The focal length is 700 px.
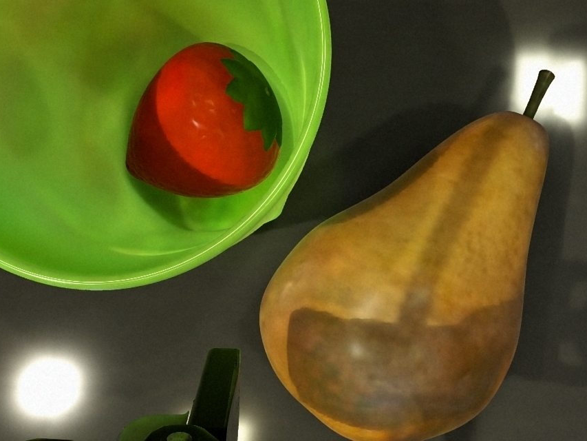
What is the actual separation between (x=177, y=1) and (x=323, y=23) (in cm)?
8.2

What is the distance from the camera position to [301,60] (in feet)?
0.536

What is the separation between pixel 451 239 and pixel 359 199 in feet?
0.206

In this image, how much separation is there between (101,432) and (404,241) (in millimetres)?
129

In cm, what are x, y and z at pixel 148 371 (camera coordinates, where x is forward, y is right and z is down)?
(23.7, -4.9, 5.1)

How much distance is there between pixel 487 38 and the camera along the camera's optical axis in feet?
0.771

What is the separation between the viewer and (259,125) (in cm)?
19.9

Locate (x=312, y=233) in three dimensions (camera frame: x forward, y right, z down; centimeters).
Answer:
(19.4, 0.5, 0.4)

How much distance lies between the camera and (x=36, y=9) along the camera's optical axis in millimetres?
169

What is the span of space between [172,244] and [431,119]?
3.96 inches

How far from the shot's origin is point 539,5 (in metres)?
0.234

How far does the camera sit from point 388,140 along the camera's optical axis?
23.5 centimetres

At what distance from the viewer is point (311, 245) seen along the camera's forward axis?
7.38 inches

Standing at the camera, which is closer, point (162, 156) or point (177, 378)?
point (162, 156)

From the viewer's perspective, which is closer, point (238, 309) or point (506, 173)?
point (506, 173)

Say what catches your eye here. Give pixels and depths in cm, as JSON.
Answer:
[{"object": "red toy food", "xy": [214, 135], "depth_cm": 19.2}, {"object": "pear", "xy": [359, 332], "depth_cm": 17.0}]

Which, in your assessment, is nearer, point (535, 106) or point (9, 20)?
point (9, 20)

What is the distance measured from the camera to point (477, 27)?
235mm
